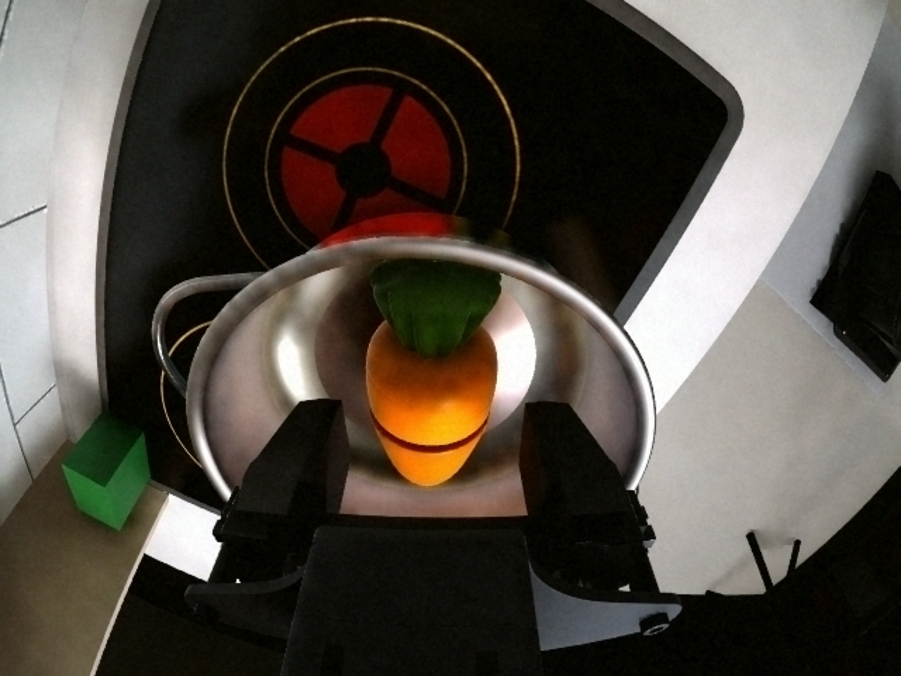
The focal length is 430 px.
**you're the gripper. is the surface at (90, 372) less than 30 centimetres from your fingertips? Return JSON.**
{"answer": true}

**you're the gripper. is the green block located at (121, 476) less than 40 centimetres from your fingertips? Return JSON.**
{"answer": true}

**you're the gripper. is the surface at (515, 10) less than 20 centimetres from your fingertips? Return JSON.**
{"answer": true}

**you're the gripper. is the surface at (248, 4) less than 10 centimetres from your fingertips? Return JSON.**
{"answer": false}

